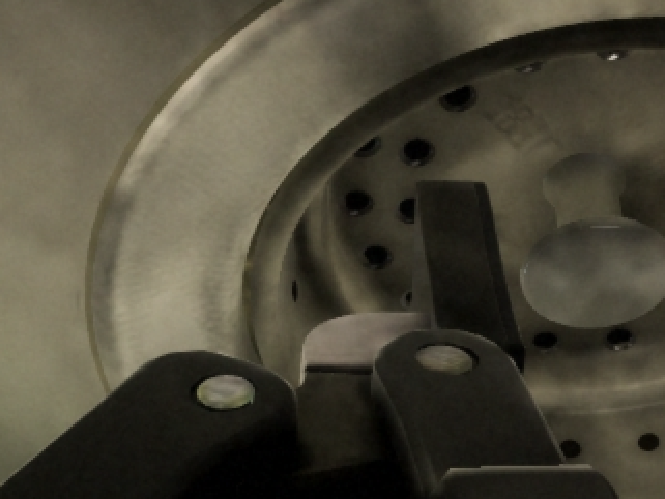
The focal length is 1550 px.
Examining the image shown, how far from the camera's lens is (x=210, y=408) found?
0.119 meters

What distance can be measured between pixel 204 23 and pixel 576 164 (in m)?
0.063

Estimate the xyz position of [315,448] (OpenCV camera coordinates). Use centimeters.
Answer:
(-0.1, 1.6, 12.3)

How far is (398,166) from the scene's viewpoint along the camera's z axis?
19.6cm

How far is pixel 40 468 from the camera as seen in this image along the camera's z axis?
4.28 inches

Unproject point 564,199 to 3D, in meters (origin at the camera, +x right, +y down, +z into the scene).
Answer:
(0.028, -0.006, 0.192)

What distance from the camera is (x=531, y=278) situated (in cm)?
18.6

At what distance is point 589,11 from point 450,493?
6.2cm

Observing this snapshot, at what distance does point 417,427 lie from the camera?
0.115 meters

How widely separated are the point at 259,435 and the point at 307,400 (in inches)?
0.53

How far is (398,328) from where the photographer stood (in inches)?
5.57

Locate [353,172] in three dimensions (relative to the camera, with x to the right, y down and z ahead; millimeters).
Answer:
(3, -10, 196)

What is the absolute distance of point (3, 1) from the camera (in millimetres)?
145

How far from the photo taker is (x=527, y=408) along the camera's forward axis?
119 millimetres

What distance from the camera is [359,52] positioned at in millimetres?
151
